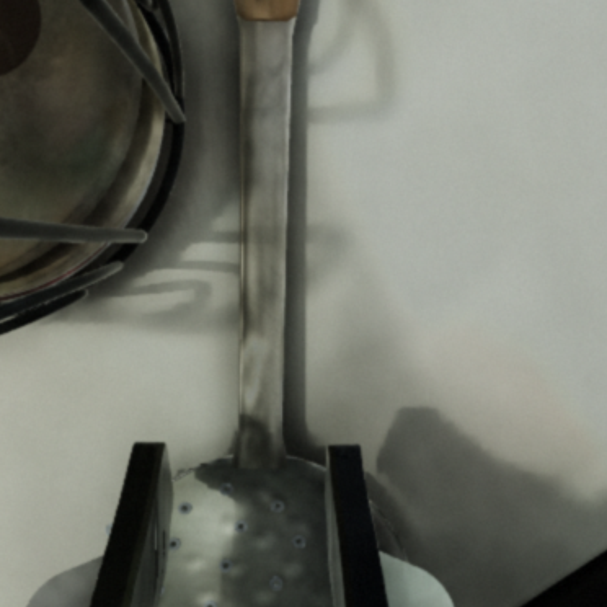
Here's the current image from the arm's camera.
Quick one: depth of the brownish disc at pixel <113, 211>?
around 0.123 meters
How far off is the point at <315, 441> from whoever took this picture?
around 0.159 meters
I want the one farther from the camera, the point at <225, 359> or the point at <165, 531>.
the point at <225, 359>
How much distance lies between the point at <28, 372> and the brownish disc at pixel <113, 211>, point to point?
around 0.063 meters
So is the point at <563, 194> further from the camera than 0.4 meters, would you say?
no
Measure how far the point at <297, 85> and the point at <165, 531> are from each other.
around 0.120 meters
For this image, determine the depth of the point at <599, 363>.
around 0.160 meters
